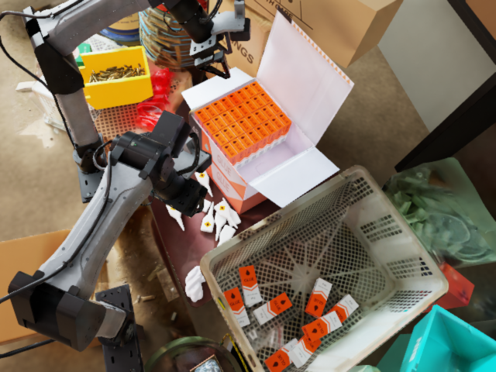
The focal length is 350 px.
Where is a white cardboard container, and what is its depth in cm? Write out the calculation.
Position in the image: (297, 90)
Edge pixels: (218, 168), (334, 63)
Apparent size = √((334 - 218)² + (168 - 63)²) = 156 px
Real size ≈ 36.2 cm
Depth = focal length × real size / apparent size = 350 × 36.2 / 156 = 81.2 cm
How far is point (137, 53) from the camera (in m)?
1.19
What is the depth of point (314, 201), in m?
0.89
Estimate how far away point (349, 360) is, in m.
0.73
